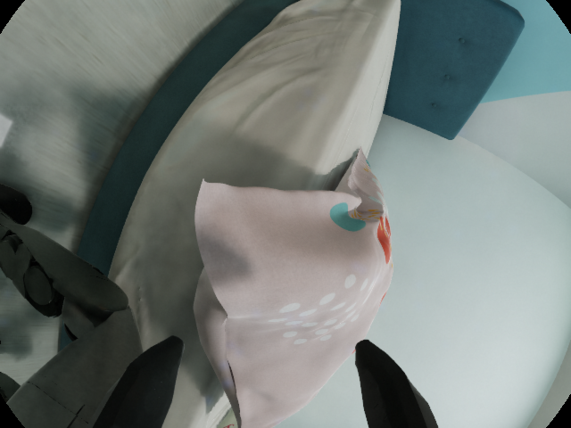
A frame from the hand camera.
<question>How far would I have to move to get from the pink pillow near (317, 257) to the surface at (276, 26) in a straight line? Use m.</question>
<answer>0.473</answer>
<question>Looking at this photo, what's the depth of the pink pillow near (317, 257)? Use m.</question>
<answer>0.142</answer>
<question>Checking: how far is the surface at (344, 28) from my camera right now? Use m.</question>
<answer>0.356</answer>
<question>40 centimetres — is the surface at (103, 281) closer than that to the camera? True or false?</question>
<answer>true</answer>
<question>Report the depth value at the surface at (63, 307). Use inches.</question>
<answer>6.8</answer>
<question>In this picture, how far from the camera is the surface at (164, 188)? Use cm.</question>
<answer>31.0</answer>
